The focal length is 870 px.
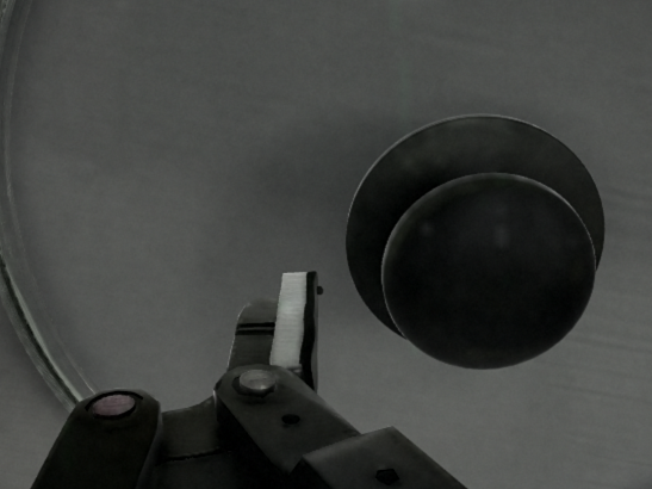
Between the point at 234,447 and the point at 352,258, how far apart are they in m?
0.094

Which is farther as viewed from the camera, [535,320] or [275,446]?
[535,320]

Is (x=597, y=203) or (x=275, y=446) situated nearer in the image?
(x=275, y=446)

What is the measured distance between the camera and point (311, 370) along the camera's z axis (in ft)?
0.414

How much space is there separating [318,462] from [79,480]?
0.028 metres

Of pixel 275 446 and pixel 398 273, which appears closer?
pixel 275 446

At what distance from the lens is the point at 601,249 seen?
0.656 feet

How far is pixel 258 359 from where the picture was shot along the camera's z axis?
0.132 metres

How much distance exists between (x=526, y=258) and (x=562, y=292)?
0.038ft

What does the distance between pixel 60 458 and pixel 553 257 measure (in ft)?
0.354

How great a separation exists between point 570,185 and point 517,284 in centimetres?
3.1

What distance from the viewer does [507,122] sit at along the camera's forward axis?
0.619 ft

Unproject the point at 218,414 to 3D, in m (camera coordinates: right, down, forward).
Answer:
(-0.014, 0.022, 0.114)

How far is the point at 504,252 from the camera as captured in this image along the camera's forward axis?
0.172m

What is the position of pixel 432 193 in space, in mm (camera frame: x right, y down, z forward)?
(21, -10, 176)

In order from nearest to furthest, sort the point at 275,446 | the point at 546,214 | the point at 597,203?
the point at 275,446, the point at 546,214, the point at 597,203

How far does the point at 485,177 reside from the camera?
0.174 meters

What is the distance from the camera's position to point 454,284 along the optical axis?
0.175 meters

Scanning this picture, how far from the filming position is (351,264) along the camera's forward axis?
20.2 centimetres

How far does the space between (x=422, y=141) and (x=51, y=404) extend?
13.9cm

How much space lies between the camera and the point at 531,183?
0.570 feet

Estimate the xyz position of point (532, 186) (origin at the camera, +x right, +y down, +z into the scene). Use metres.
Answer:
(0.041, -0.011, 0.173)

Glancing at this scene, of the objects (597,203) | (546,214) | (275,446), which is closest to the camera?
(275,446)
